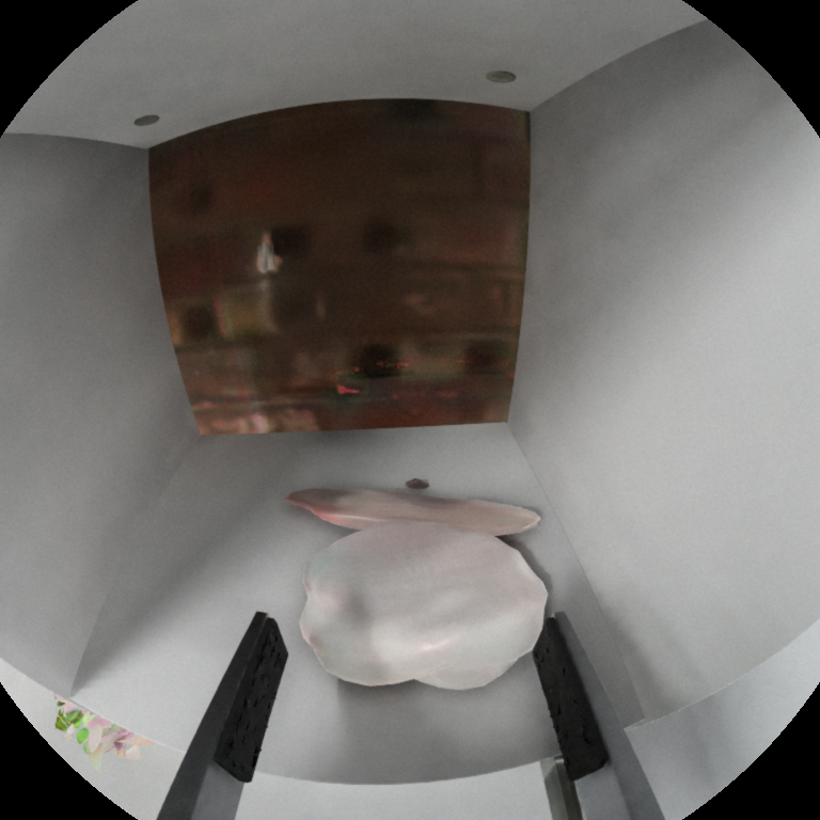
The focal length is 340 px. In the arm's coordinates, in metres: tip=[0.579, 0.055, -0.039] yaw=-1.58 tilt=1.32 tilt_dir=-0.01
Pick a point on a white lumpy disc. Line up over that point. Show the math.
White lumpy disc: at (435, 566)
Going straight down, the gripper lands at: (410, 663)
Gap right in the picture: about 0.011 m
Gap up in the picture: about 0.045 m
Picture right, in the arm's axes = (cos(yaw), sin(yaw)) = (cos(-1.58), sin(-1.58)) = (-0.009, -1.000)
Picture up, in the arm's axes = (-sin(yaw), cos(yaw)) = (1.000, -0.009)
Move = gap right * picture right + gap up * picture up = 0.011 * (-0.009, -1.000) + 0.045 * (1.000, -0.009) = (0.045, -0.011) m
Goal = tip + move = (0.579, 0.055) + (0.045, -0.011) = (0.624, 0.044) m
Length of the move = sqrt(0.045^2 + (-0.011)^2) = 0.046 m
Lined up already (within 0.02 m)? 0.046 >= 0.02, so no
